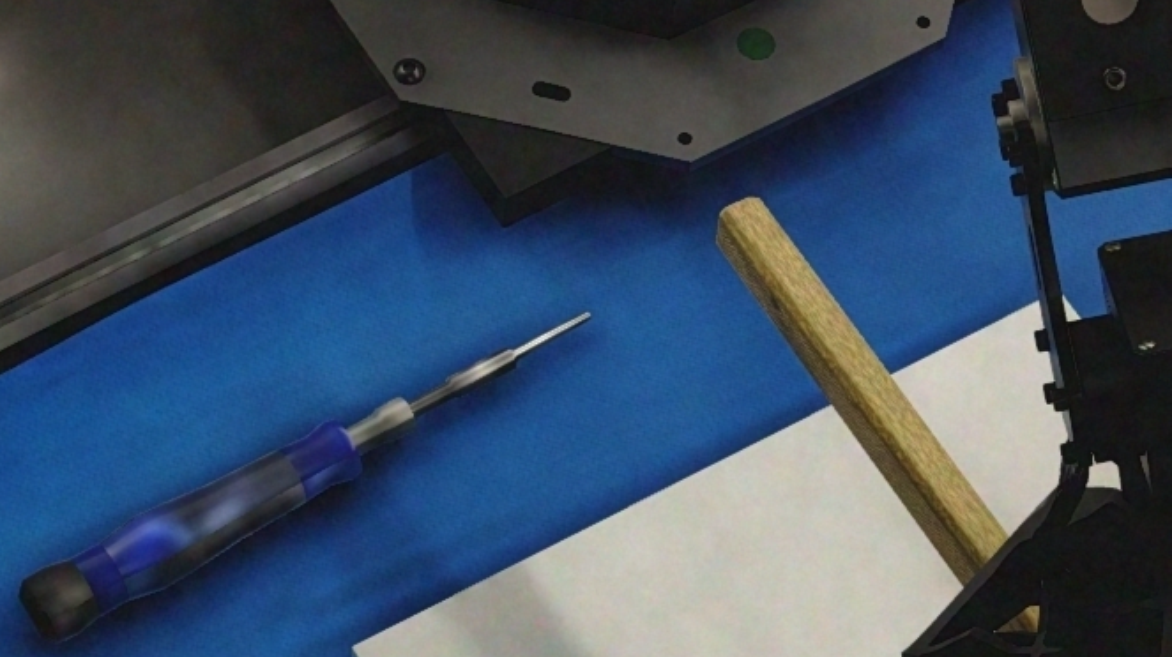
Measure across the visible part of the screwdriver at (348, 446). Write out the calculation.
True size ≈ 17.6 cm
Edges: (26, 617), (590, 319)
Size in the image = sqrt((590 - 26)^2 + (617 - 319)^2) = 638 px
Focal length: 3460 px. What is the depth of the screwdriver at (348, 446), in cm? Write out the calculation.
Depth = focal length * true size / size in the image = 3460 * 17.6 / 638 = 95.4 cm
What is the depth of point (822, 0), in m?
0.979
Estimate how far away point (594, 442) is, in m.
0.938
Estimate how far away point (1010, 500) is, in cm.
91.6
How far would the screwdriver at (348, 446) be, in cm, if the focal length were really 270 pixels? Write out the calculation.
Depth = focal length * true size / size in the image = 270 * 17.6 / 638 = 7.4 cm
